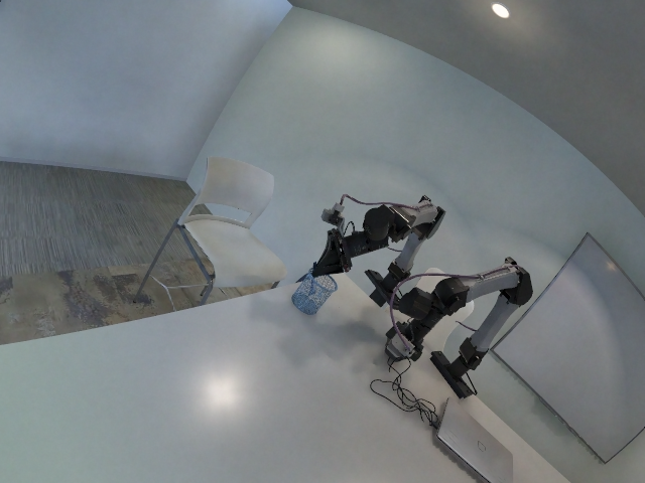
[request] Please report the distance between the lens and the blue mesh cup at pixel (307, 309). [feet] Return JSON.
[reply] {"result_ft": 2.6}
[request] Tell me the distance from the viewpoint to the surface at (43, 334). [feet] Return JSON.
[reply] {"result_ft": 3.3}
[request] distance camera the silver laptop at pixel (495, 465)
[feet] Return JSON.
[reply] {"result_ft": 1.8}
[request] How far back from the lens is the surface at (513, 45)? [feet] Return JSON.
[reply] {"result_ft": 3.8}
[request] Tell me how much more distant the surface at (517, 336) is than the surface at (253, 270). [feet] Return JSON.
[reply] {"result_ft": 1.2}
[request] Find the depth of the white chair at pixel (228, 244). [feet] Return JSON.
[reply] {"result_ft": 5.0}
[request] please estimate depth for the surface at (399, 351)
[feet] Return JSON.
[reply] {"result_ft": 2.3}
